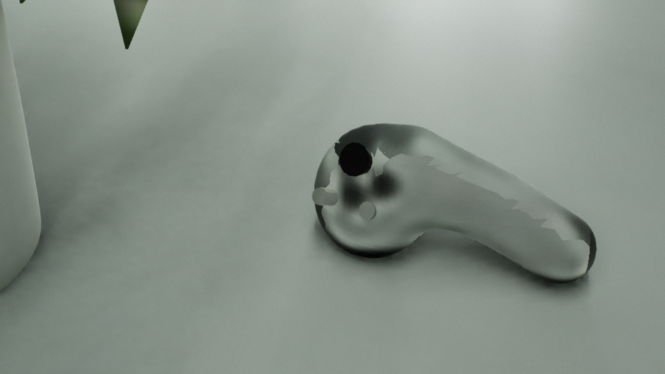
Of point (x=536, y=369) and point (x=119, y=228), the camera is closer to point (x=536, y=369).
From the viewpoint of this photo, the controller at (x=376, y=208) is 34 centimetres away.
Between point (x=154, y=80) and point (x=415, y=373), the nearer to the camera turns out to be point (x=415, y=373).
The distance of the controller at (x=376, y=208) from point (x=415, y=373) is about 8 centimetres.
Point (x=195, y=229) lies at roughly 37 centimetres from the camera.
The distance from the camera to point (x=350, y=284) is 34 centimetres.
